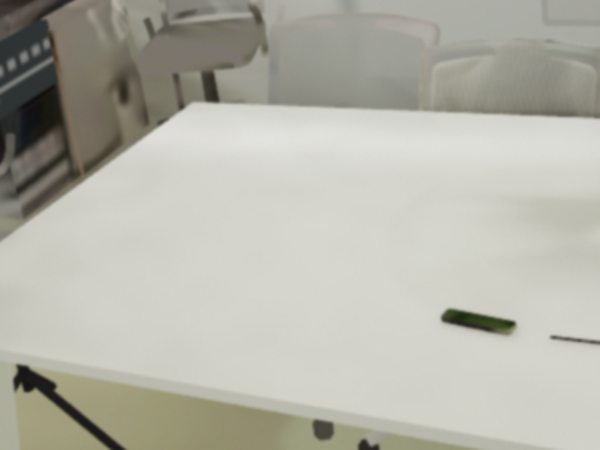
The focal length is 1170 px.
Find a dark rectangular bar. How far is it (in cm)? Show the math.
Location: (491, 326)
Edge pixels: (443, 314), (515, 329)
Apparent span = √((515 − 443)² + (329 − 314)²) = 74 px
True span ≈ 12.8 cm
Distance = focal length × true span ÷ apparent span = 1170 × 12.8 ÷ 74 = 202.4 cm
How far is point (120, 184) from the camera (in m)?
2.756
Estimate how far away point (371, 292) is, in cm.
213.3
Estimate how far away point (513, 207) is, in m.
2.343
